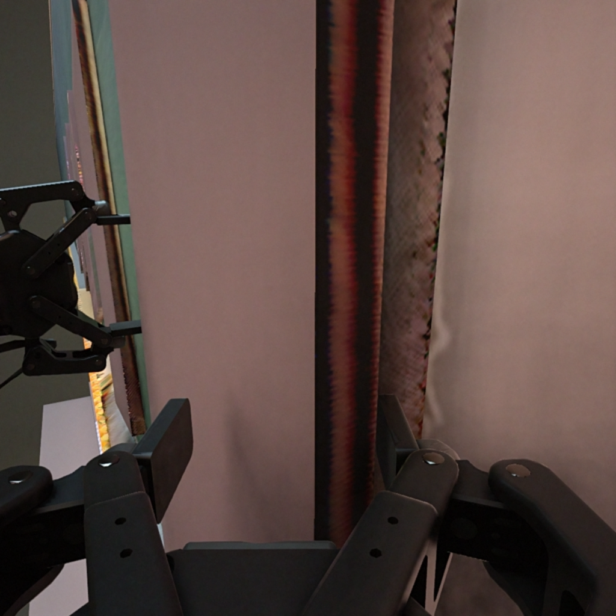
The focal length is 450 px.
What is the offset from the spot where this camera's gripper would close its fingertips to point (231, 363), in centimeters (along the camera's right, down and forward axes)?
(-1.9, -1.8, 0.3)

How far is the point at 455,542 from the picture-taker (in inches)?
4.17

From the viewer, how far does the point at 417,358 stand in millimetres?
181

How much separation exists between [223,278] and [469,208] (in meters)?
0.09

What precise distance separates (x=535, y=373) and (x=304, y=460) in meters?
0.07

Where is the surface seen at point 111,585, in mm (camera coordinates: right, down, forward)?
(-31, 43, 70)

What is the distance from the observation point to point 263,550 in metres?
0.09

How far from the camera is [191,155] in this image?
0.587 ft

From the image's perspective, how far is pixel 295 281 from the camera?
11.1cm

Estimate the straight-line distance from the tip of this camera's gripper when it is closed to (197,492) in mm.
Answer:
126

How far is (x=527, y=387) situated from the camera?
5.33 inches

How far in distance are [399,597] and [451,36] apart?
16.3cm

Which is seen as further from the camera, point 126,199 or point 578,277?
point 126,199

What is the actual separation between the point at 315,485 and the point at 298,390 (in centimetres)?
2.5

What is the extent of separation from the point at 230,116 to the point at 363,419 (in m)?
0.10

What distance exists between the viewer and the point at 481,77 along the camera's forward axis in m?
0.14

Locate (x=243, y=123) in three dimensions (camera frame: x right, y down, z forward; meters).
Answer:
(-0.018, -0.052, 0.127)

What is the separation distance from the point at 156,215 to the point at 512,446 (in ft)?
0.71

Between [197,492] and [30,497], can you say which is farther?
[197,492]

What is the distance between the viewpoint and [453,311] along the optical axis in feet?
0.52

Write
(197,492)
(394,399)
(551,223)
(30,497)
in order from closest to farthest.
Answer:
(30,497) → (551,223) → (394,399) → (197,492)

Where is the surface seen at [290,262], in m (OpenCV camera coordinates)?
(-0.004, -0.011, 0.112)

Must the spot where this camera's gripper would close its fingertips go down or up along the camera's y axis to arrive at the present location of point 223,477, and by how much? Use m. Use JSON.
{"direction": "down", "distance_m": 0.036}

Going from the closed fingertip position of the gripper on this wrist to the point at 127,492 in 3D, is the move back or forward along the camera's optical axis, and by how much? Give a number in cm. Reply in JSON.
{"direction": "back", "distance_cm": 6.4}

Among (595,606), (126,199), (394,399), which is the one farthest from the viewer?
(126,199)

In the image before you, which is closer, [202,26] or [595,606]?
[595,606]

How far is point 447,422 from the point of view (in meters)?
0.17
